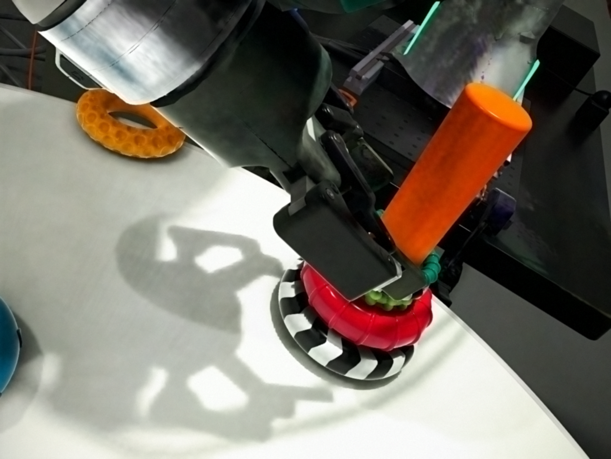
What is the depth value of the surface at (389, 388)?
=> 390 millimetres
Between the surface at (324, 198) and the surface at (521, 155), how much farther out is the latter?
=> 572 millimetres
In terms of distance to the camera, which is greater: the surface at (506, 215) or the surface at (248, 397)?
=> The surface at (506, 215)
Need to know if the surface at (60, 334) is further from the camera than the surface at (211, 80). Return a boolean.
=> True
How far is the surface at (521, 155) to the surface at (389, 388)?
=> 532 millimetres
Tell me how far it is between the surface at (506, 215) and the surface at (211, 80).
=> 428 millimetres
